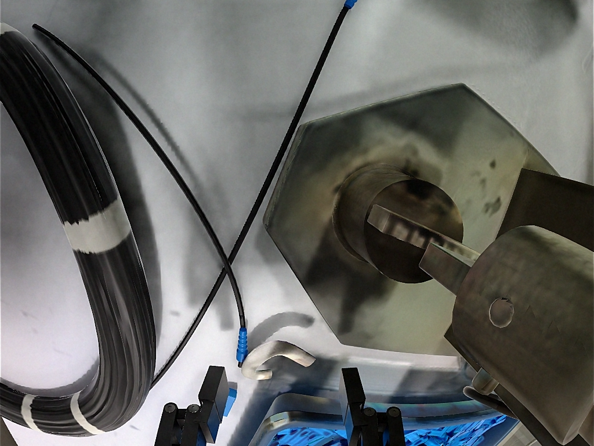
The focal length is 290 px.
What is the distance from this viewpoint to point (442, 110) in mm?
121

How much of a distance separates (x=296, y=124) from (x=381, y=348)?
132 mm

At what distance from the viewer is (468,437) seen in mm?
225

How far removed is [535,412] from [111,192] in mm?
140

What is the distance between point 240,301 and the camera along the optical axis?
0.141m

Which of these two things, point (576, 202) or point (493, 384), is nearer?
point (493, 384)

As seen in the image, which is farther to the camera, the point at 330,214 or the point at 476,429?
the point at 476,429

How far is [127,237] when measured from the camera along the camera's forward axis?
106 millimetres

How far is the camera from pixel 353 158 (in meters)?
0.121

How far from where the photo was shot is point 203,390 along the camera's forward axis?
4.18 inches

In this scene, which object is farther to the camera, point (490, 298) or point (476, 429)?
point (476, 429)

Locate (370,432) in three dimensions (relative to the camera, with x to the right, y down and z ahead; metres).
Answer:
(0.028, 0.078, 0.088)

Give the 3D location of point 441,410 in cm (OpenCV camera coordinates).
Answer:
(12.1, 15.7, 19.0)

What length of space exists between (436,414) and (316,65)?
0.253 meters

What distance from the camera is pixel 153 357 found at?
124 mm

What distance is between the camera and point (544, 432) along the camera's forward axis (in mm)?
75

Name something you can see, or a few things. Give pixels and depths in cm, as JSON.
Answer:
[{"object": "black wire coil", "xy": [102, 263], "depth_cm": 9.6}, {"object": "off-white curved strip", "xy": [270, 347], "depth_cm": 14.0}, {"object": "thin black cable", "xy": [240, 306], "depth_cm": 14.2}, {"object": "blue tray", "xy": [321, 407], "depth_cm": 15.9}]
